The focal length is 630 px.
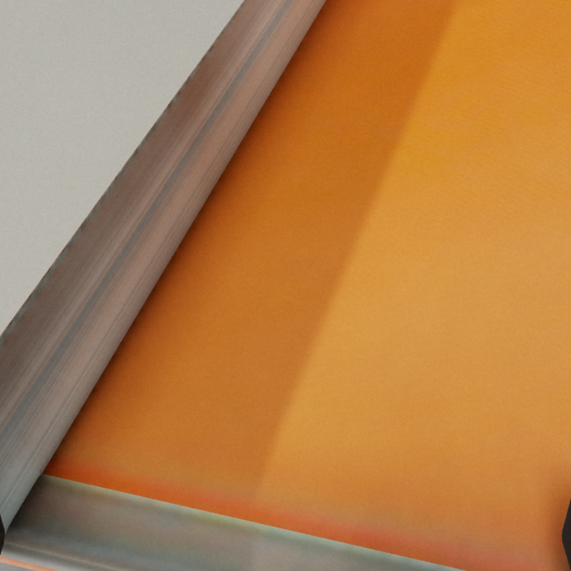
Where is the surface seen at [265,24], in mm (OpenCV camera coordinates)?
(-5, -70, 169)

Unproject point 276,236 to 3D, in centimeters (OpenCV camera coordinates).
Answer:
(-0.2, -1.3, 16.2)

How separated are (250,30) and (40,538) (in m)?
0.126

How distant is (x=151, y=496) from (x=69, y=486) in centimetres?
1.7

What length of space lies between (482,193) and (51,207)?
0.112m

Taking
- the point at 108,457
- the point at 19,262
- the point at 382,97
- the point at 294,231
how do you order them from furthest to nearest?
the point at 382,97
the point at 294,231
the point at 108,457
the point at 19,262

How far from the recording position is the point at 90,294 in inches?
4.85

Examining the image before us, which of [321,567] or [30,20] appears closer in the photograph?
[321,567]

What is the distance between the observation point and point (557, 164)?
17.7 centimetres

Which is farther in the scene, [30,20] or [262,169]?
[262,169]

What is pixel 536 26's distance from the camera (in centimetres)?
21.2

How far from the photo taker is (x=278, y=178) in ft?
0.569

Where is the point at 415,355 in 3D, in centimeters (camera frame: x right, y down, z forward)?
(3.0, 1.6, 14.4)

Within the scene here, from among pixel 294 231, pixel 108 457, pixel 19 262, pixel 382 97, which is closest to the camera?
pixel 19 262

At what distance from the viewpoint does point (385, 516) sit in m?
0.124

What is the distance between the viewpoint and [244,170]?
0.574ft

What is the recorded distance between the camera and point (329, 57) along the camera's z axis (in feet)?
0.663

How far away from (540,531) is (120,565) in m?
0.082

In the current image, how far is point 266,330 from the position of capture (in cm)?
14.7

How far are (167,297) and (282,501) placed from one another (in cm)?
5.6

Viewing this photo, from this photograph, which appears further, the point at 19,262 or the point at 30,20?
the point at 30,20

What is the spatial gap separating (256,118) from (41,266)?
0.097 metres

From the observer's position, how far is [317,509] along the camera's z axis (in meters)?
0.125
